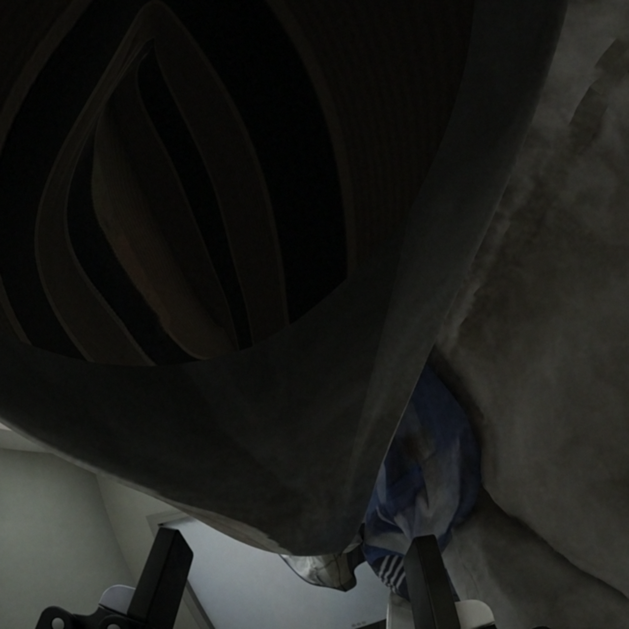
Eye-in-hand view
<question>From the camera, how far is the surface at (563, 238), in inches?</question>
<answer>Estimated at 2.5 in.</answer>
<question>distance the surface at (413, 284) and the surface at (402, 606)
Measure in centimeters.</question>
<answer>61.1 cm or so.</answer>
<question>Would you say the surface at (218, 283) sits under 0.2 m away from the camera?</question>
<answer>no</answer>
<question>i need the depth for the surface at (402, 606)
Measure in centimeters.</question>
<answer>It's 34.6 cm away.</answer>
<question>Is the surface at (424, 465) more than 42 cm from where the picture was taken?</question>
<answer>no</answer>
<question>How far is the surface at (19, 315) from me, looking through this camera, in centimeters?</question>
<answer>I'd say 8.1 cm.</answer>
